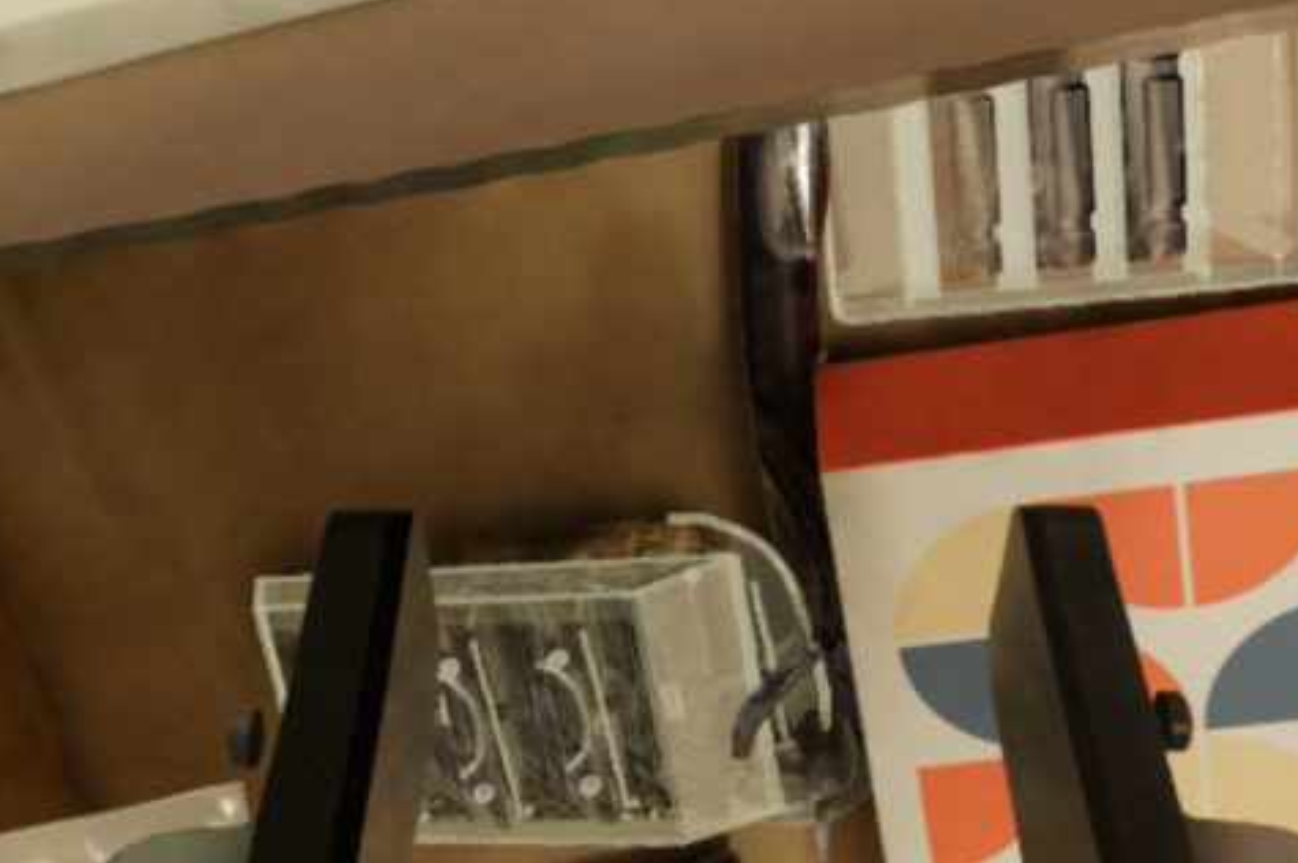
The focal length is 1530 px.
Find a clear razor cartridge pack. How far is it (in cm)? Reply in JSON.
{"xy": [627, 645], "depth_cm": 23.7}
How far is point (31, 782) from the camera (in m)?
0.26
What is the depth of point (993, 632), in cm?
13.2
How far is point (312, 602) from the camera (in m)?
0.11
